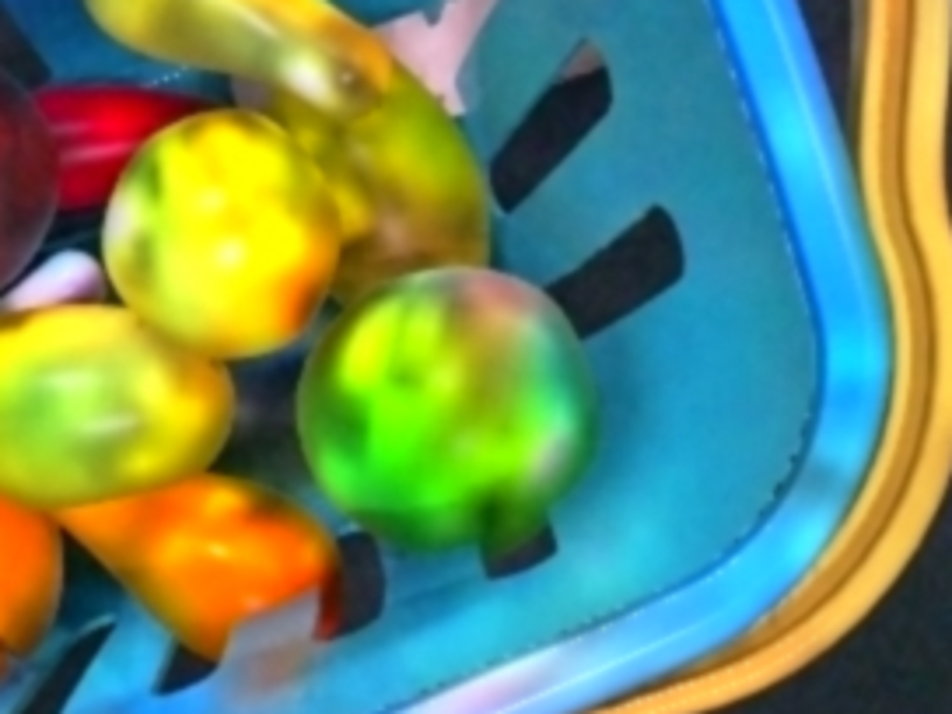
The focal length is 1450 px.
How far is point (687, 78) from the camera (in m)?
0.206
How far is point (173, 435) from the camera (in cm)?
27.7
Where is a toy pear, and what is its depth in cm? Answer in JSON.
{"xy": [257, 12], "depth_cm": 27.1}
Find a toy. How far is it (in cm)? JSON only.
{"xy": [155, 400], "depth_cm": 27.5}
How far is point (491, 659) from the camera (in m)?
0.196
